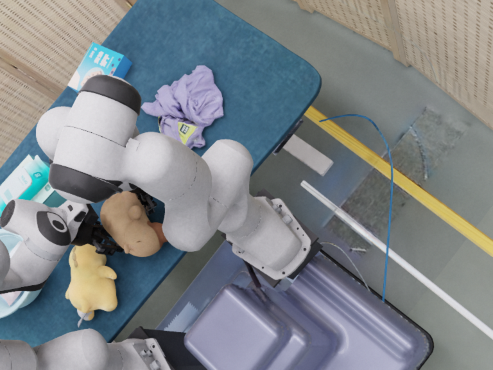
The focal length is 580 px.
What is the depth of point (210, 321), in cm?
148.8
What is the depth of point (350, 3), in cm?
214.2
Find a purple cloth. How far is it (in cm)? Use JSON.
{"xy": [172, 104], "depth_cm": 169.2}
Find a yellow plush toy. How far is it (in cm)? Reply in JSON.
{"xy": [86, 277], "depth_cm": 157.2}
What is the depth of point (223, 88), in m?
1.70
